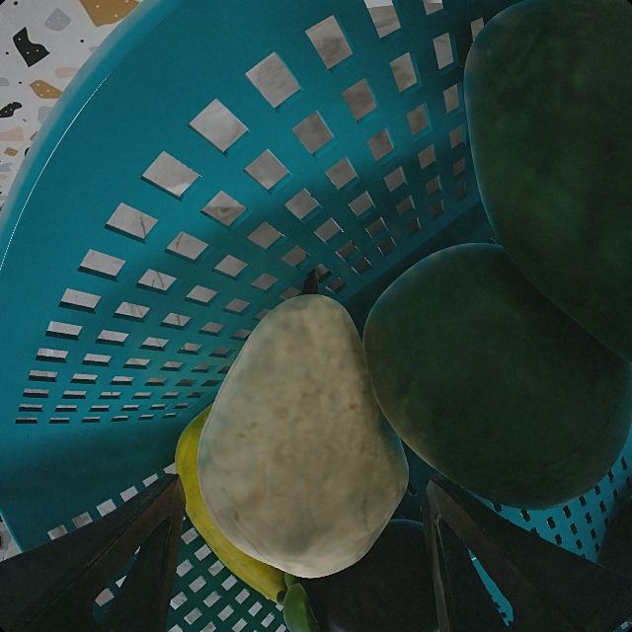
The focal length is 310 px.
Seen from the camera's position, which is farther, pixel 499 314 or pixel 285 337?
pixel 285 337

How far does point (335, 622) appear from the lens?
64mm

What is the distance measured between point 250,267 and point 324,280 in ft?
0.10

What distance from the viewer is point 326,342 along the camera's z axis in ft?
0.24

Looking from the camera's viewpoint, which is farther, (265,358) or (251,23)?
(265,358)

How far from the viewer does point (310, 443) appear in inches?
2.55

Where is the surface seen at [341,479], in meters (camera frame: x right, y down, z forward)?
(0.006, 0.039, 0.065)

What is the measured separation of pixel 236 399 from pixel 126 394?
0.05 metres

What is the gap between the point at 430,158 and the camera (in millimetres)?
110

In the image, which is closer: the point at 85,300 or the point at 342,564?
the point at 342,564

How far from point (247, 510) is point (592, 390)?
0.08m

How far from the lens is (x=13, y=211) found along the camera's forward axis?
0.03m

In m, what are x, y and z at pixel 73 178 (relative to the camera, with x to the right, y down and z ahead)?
(-0.033, -0.019, 0.030)

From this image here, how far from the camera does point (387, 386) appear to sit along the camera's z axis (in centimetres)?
6.5

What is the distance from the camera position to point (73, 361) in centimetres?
6.0

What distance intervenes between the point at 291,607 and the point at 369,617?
27 millimetres

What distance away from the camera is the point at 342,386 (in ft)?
0.23
